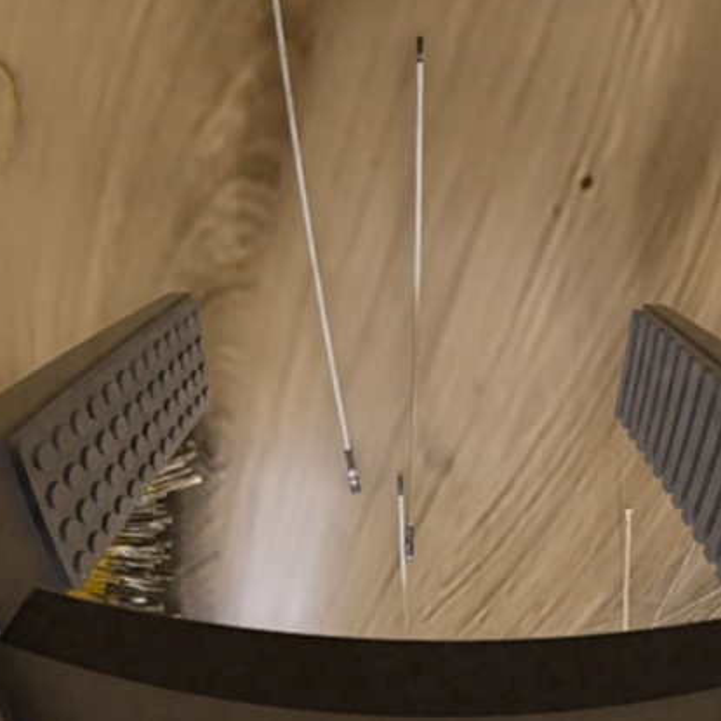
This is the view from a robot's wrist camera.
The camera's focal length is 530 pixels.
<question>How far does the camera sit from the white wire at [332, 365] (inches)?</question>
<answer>4.9 inches, roughly.</answer>
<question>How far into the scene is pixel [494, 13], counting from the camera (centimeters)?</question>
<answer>9.3 centimeters, roughly.</answer>
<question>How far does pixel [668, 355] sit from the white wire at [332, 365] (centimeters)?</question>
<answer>Roughly 7.4 centimeters in a straight line.</answer>
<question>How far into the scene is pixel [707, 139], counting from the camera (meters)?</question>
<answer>The camera is 0.096 meters from pixel [707, 139].</answer>
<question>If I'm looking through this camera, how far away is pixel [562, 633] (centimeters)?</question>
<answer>15.7 centimeters, roughly.</answer>
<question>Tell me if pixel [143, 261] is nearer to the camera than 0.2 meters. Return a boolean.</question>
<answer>true</answer>
